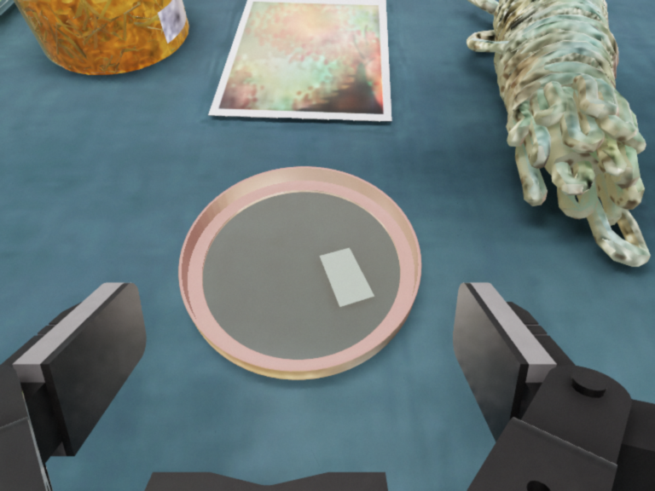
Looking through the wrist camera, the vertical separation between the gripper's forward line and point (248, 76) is 6.2 cm up.
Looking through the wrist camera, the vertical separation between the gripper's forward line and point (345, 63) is 6.9 cm up.
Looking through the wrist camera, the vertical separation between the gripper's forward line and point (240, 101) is 5.0 cm up.
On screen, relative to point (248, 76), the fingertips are lower.
